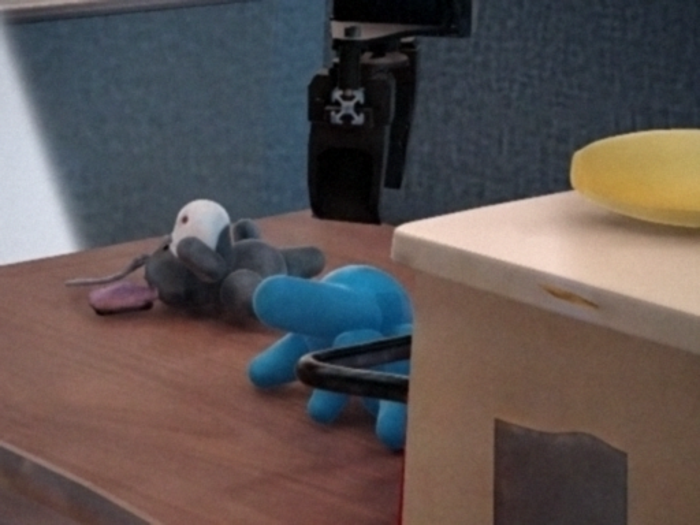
Is the spot at pixel column 12, row 335 nearer the camera than the yellow banana near column 655, row 166 is? Yes or no?
No.
nearer the camera? the drawer near column 339, row 379 or the spot at pixel column 131, row 305
Reply in plain English.
Going with the drawer near column 339, row 379.
Am I right that the spot at pixel column 82, row 416 is closer to the camera than the spot at pixel column 93, row 271, or not? Yes or no?
Yes.
I need to know: is the spot at pixel column 185, row 460 nearer the camera than the grey plush toy near column 207, row 272 is? Yes or no?
Yes.
I'd like the distance from the camera to the spot at pixel column 543, row 393. Use mm. Reply in plain English.
That's 674 mm.
